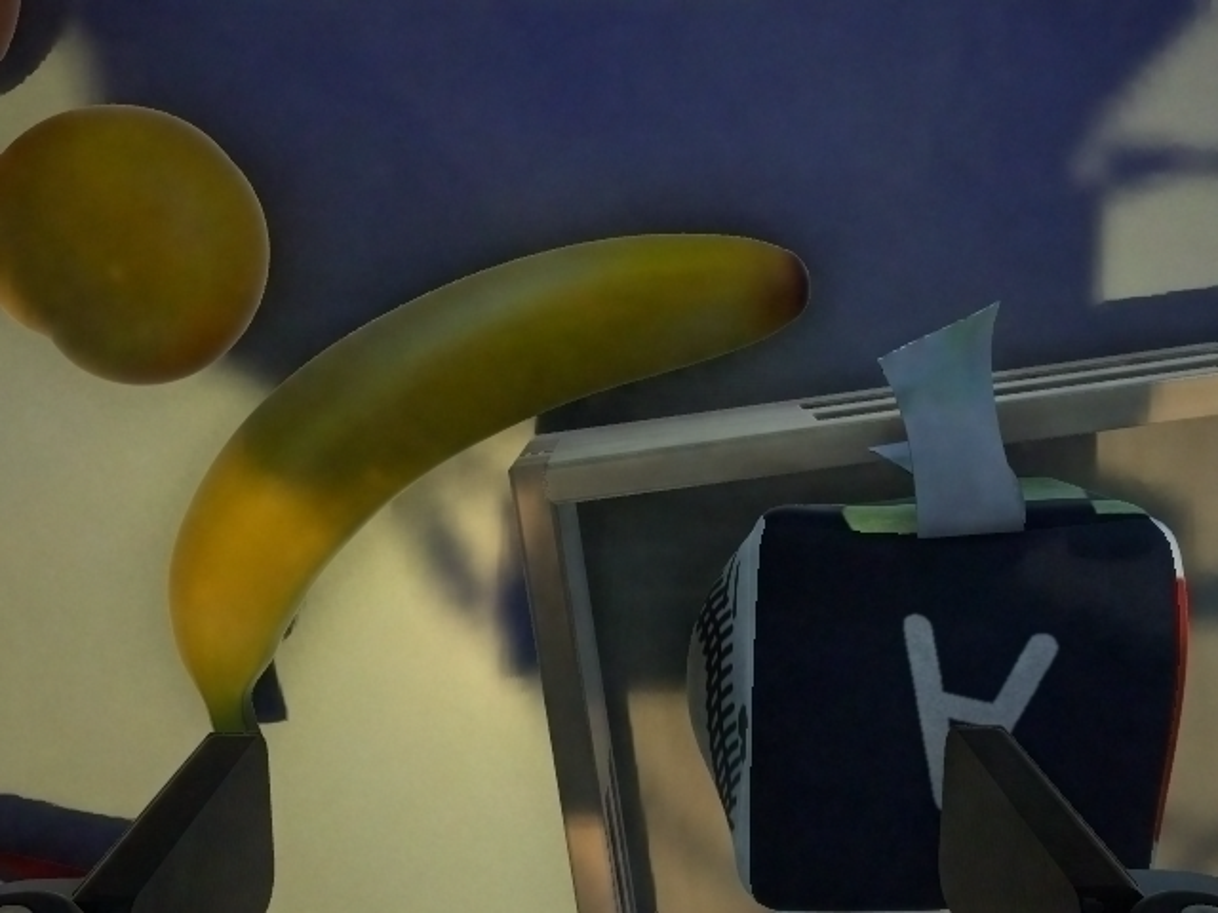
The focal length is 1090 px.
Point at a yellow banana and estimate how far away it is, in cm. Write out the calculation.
Pixel: (505, 369)
Edges: (173, 634), (689, 233)
Size in the image = √((689 - 173)² + (634 - 233)²) = 653 px
True size ≈ 14.9 cm
Distance = focal length × true size / size in the image = 1090 × 14.9 / 653 = 24.9 cm
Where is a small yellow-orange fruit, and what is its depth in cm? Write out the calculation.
Pixel: (122, 242)
Edges: (135, 106), (135, 386)
Size in the image = 386 - 106 = 280 px
True size ≈ 5.8 cm
Distance = focal length × true size / size in the image = 1090 × 5.8 / 280 = 22.6 cm
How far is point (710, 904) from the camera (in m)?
0.285
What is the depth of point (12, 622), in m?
0.284
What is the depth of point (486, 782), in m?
0.288
